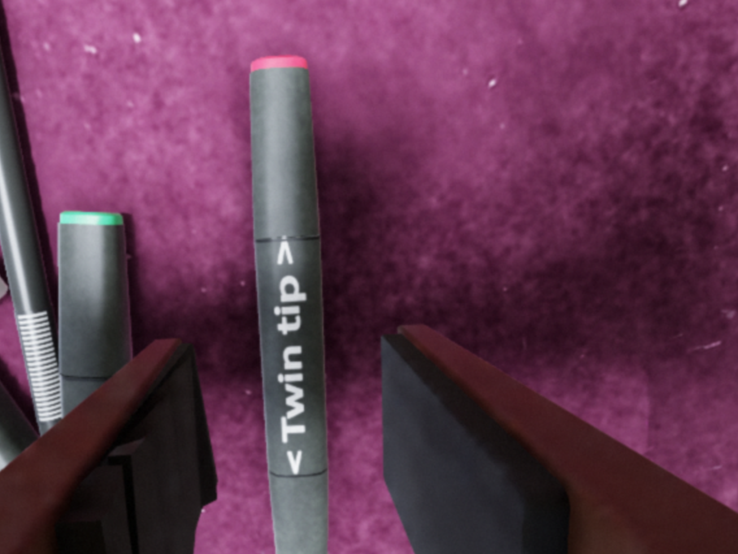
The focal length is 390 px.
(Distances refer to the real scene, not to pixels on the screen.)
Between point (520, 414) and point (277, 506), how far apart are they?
0.270 ft

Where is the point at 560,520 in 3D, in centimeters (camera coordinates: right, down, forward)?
(1.1, 1.6, 3.0)

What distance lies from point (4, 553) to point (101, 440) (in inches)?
0.46

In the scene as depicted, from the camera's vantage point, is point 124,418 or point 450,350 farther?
point 450,350

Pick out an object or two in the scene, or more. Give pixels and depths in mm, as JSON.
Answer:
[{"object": "thin black pen", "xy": [44, 371], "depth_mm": 78}]

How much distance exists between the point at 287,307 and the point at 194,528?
4.7cm

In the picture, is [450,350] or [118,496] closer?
[118,496]

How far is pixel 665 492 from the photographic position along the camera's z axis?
30 millimetres

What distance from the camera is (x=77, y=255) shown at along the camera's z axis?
73 mm

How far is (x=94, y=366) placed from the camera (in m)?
0.076

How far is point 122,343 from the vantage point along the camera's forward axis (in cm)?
8.1

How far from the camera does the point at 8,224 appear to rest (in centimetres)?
7.1

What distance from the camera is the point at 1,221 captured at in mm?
71

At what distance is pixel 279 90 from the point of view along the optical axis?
80mm

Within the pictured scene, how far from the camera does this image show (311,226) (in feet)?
0.283

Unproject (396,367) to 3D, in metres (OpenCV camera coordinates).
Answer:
(0.002, 0.012, 0.055)

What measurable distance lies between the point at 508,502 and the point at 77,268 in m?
0.089
